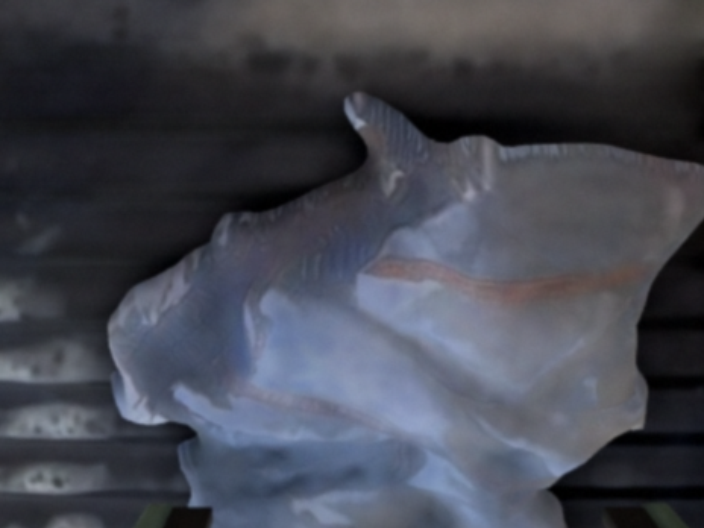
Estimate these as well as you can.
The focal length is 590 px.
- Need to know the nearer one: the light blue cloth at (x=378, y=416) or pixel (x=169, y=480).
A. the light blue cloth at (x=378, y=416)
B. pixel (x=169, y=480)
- A
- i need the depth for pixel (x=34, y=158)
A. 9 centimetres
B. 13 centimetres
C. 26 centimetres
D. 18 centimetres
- D
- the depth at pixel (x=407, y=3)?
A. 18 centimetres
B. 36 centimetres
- A
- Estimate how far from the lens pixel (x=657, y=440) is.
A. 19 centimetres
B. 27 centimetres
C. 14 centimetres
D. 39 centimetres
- A
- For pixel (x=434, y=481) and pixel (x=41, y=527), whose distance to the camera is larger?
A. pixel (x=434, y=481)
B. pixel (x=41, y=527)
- B
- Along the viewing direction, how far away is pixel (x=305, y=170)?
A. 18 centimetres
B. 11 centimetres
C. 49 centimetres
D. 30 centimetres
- A
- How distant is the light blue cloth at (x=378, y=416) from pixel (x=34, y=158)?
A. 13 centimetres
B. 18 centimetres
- A
